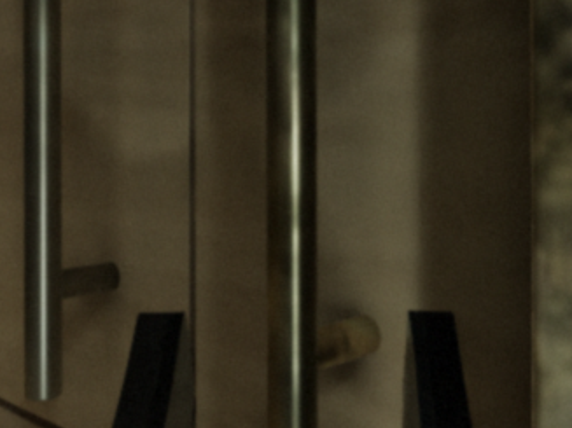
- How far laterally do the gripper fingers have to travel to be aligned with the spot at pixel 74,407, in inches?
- left 3.5 in
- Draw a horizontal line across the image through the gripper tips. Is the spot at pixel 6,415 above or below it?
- below
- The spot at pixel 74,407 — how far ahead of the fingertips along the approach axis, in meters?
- 0.116 m
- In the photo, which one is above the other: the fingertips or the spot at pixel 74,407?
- the fingertips
